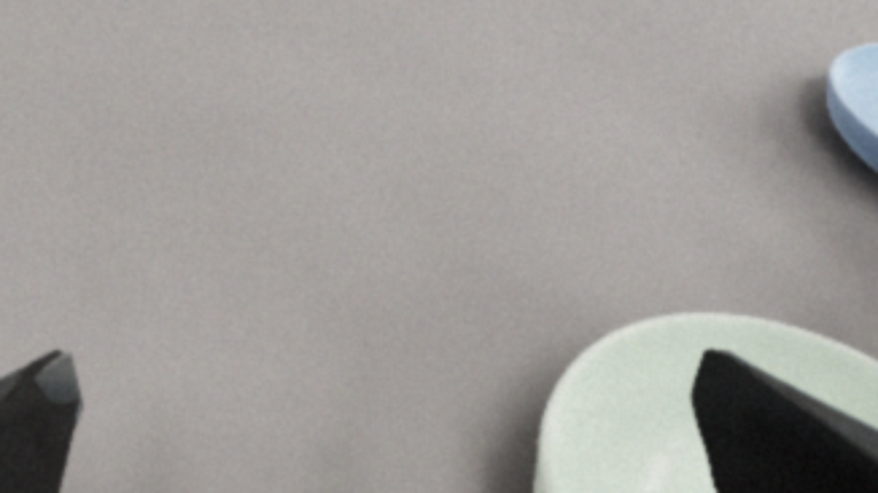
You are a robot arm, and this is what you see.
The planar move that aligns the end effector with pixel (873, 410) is one hundred forty-eight millimetres right and seventy-four millimetres down.
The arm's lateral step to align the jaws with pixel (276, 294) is forty-two millimetres left.
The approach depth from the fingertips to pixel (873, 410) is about eighty-seven millimetres.
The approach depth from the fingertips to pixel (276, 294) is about one hundred sixty-eight millimetres.
